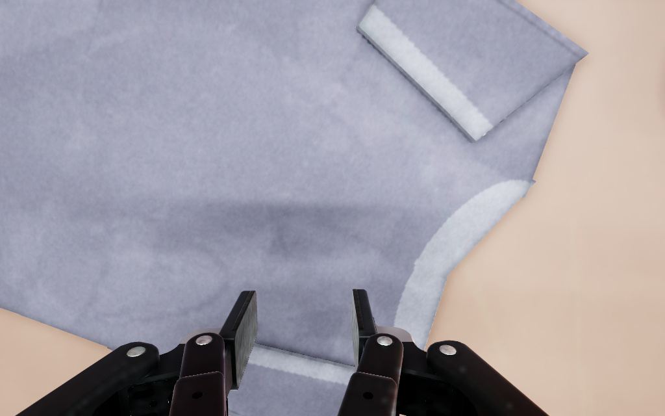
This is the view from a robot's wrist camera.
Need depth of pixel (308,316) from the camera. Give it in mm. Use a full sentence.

The estimated depth of pixel (308,316) from the camera is 249 millimetres.

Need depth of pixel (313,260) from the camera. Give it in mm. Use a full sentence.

The estimated depth of pixel (313,260) from the camera is 240 millimetres.

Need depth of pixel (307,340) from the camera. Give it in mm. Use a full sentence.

The estimated depth of pixel (307,340) from the camera is 252 millimetres.

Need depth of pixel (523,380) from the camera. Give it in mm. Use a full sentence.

The estimated depth of pixel (523,380) from the camera is 268 millimetres.

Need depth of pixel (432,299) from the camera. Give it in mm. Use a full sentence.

The estimated depth of pixel (432,299) from the camera is 247 millimetres.

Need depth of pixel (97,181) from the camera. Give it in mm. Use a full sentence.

The estimated depth of pixel (97,181) from the camera is 227 millimetres.

